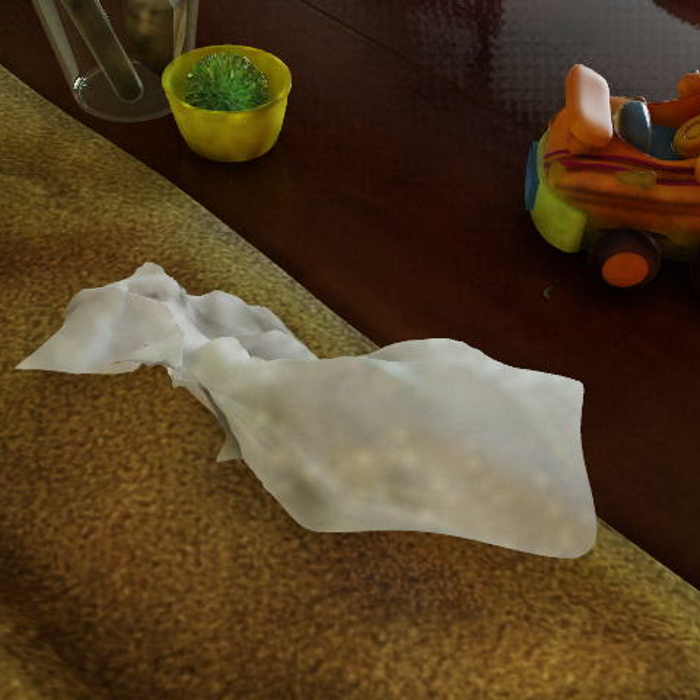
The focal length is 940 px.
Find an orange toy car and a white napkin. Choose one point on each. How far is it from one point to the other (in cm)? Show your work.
Orange toy car: pixel (605, 159), depth ~ 37.9 cm
White napkin: pixel (395, 449), depth ~ 25.0 cm
Gap in the image plane ~ 13.1 cm
Depth gap = 37.9 - 25.0 = 12.9 cm
Distance = sqrt(gap in the image plane**2 + depth gap**2) = sqrt(13.1**2 + 12.9**2) = 18.4 cm
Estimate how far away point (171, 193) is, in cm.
40.5
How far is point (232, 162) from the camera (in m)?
0.441
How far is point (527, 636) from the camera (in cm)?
27.7
